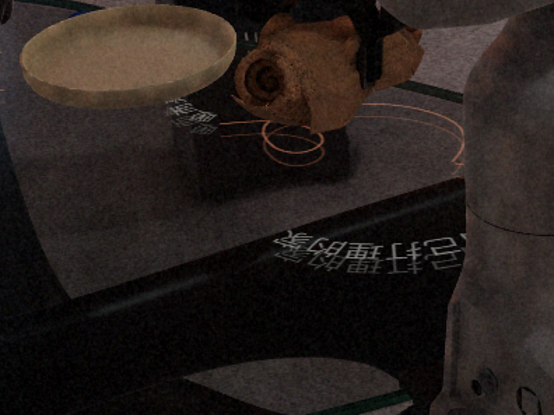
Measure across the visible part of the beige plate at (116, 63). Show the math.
True size ≈ 19.5 cm
Edge pixels: (22, 68), (236, 44)
Size in pixels = √((236 - 22)² + (68 - 44)²) = 215 px
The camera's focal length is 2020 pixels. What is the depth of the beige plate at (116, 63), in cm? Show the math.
Distance from the camera = focal length · true size / size in pixels = 2020 · 19.5 / 215 = 183.2 cm
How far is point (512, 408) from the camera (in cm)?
126.8
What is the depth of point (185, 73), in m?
1.831
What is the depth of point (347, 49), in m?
1.514
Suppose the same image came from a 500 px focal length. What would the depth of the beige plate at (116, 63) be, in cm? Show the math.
Distance from the camera = focal length · true size / size in pixels = 500 · 19.5 / 215 = 45.3 cm
